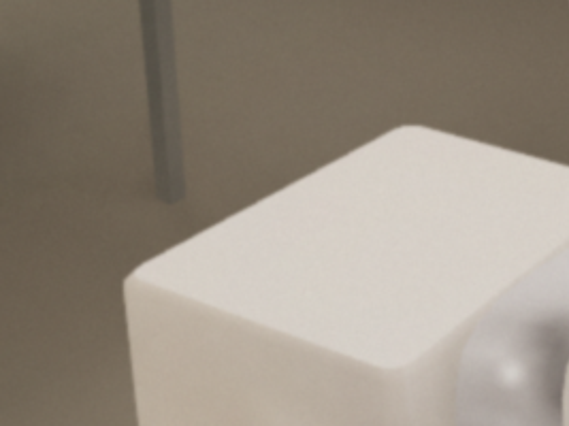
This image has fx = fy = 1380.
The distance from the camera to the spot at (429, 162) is 30.1 in.
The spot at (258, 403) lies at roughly 25.2 in from the camera.
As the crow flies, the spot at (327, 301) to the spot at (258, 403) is 2.3 in.
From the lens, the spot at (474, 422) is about 24.1 in away.
